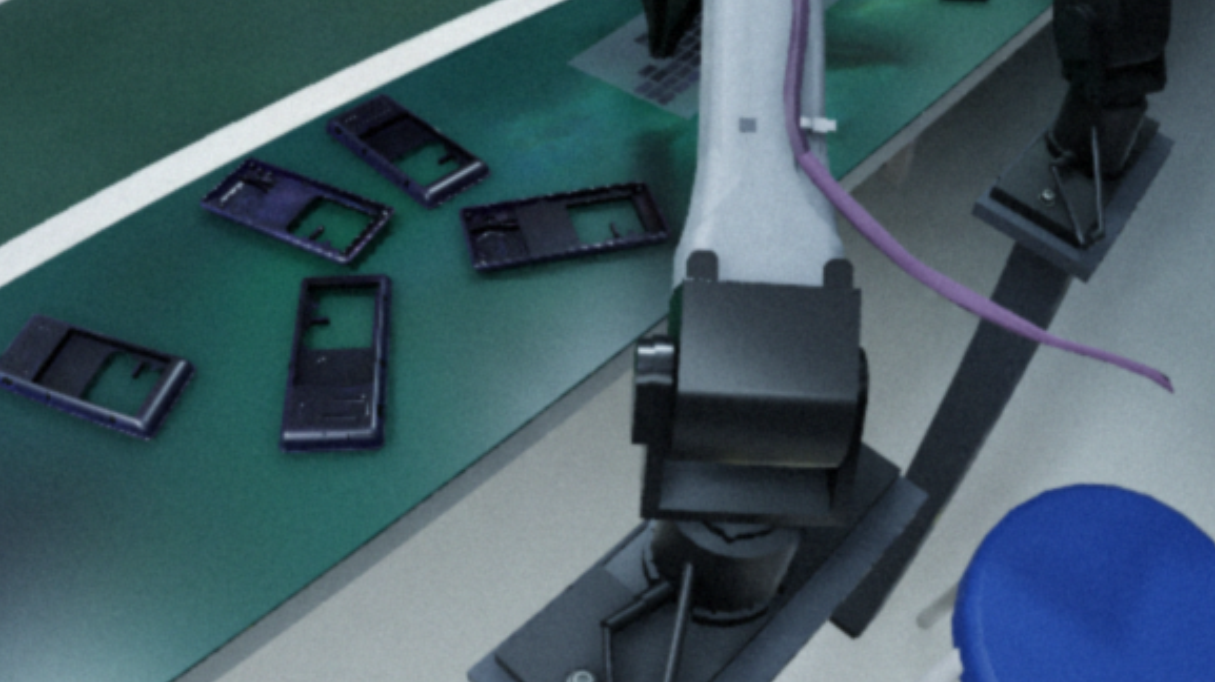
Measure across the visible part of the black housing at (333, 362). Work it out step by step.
Physical size ≈ 5.5 cm
Endpoints: (290, 361), (389, 365)
Size in the image = sqrt((389 - 290)^2 + (365 - 361)^2) = 99 px
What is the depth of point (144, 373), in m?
0.515
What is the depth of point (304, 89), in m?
0.722
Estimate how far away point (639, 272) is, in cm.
58.6
